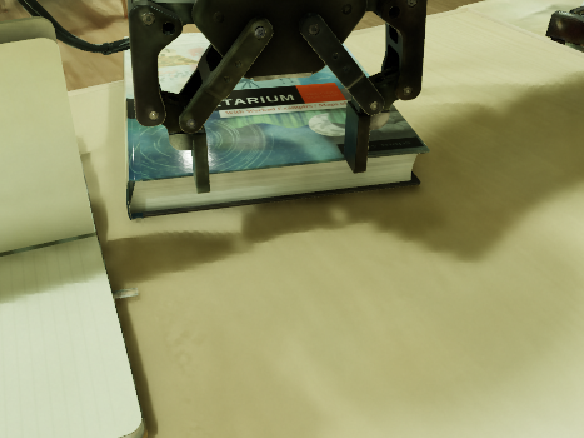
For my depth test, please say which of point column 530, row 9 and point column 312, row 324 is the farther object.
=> Point column 530, row 9.
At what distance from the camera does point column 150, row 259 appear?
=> 358 millimetres.
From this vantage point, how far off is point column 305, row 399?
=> 282 millimetres.
